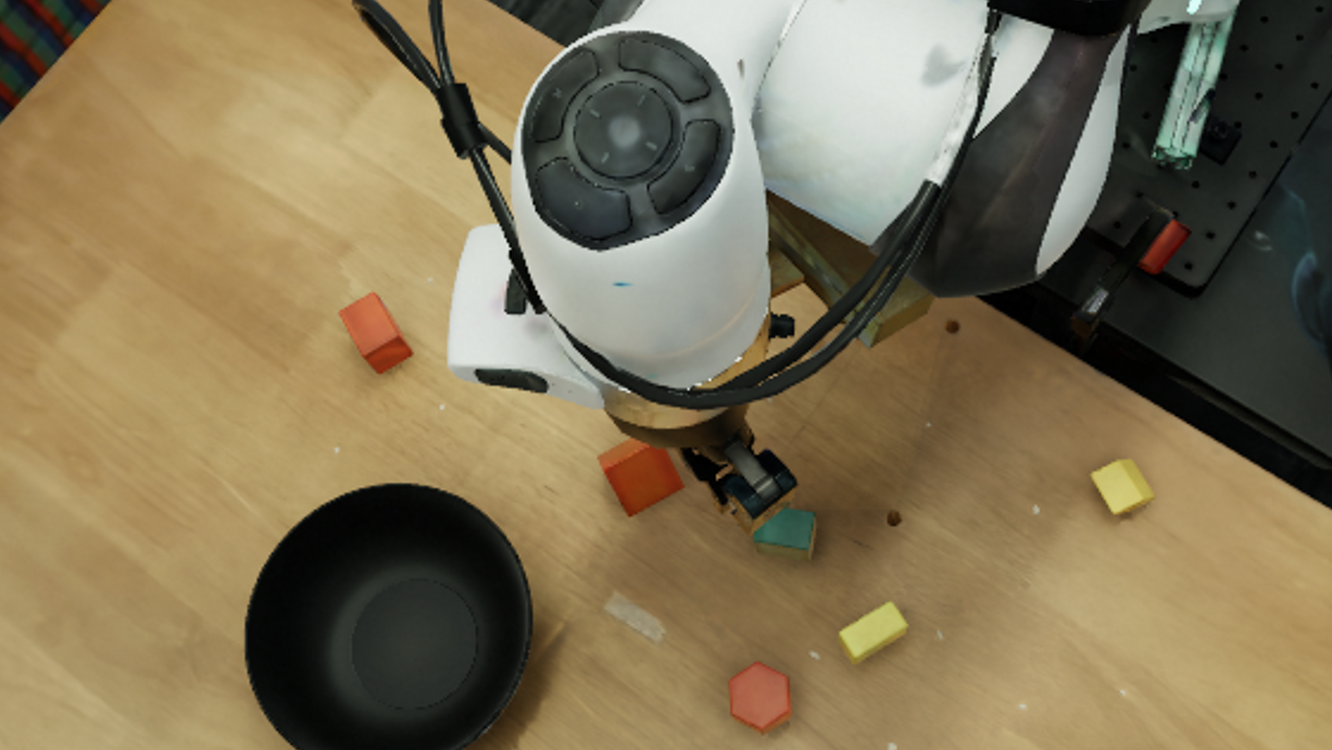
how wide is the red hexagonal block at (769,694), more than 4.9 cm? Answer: Nope
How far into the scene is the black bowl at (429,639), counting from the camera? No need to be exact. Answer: Looks like 99 cm.
